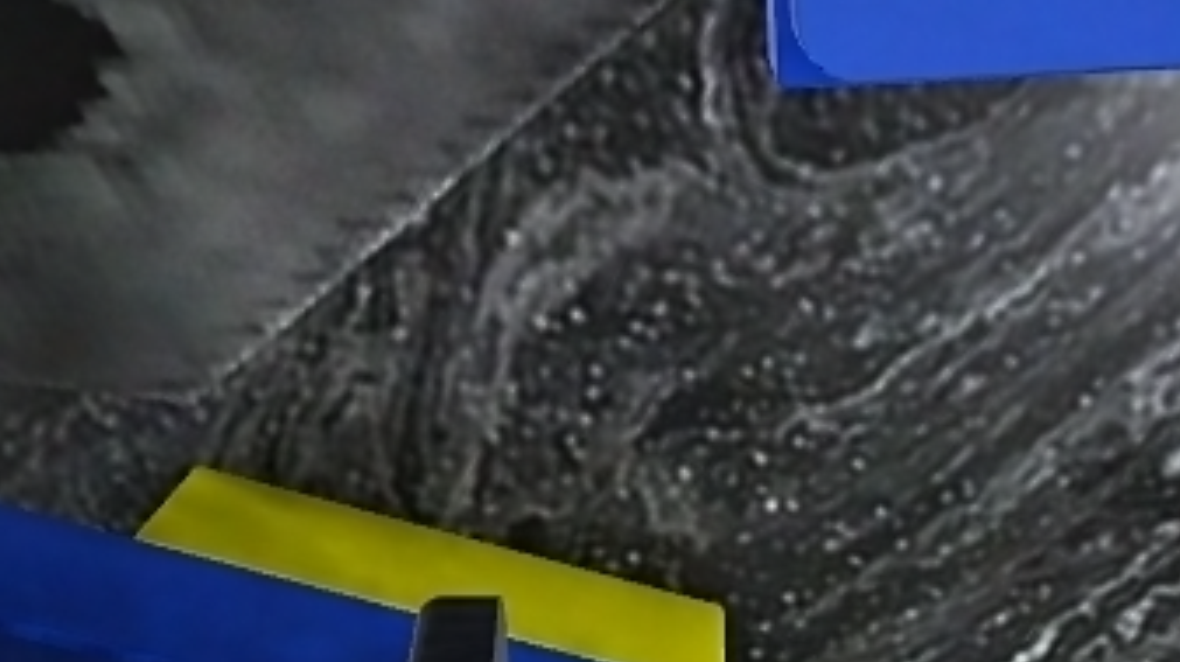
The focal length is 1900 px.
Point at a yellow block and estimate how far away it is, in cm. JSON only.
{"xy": [393, 569], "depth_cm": 30.5}
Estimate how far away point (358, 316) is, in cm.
31.6
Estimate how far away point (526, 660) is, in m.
0.29
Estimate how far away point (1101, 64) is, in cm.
24.8
